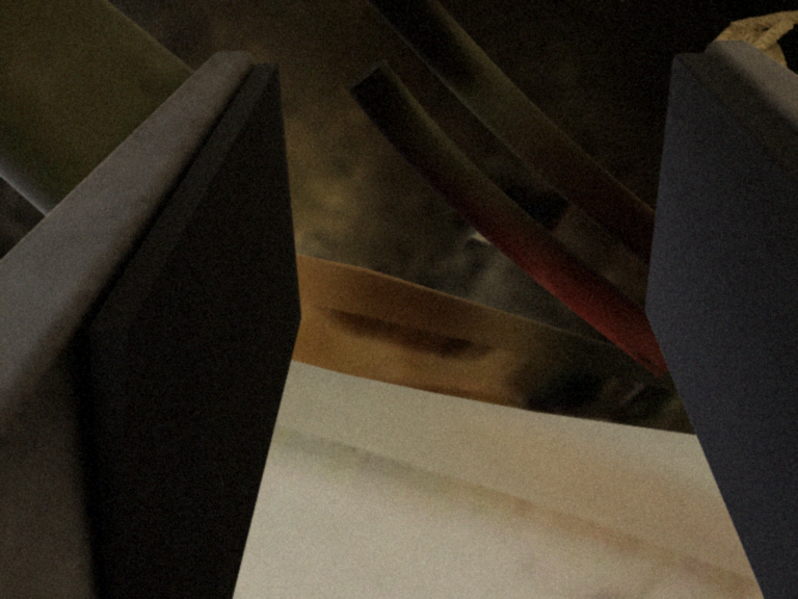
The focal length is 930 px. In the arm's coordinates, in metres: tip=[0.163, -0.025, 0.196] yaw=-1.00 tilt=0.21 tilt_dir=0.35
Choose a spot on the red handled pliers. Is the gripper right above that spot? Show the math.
Red handled pliers: pixel (514, 231)
Where the gripper would land: (421, 87)
Error right in the image ≈ 0.023 m
Error up in the image ≈ -0.036 m
Image right, in the arm's axes = (cos(yaw), sin(yaw)) = (cos(-1.00), sin(-1.00)) = (0.540, -0.841)
Image up, in the arm's axes = (-sin(yaw), cos(yaw)) = (0.841, 0.540)
Move = error right · image right + error up · image up = 0.023 · (0.540, -0.841) + (-0.036) · (0.841, 0.540) = (-0.018, -0.039) m
New position = tip + move = (0.163, -0.025) + (-0.018, -0.039) = (0.145, -0.064) m
Distance to move = √((-0.018)² + (-0.039)²) = 0.043 m
Lined up (within 0.02 m)? 0.043 ≥ 0.02, so no
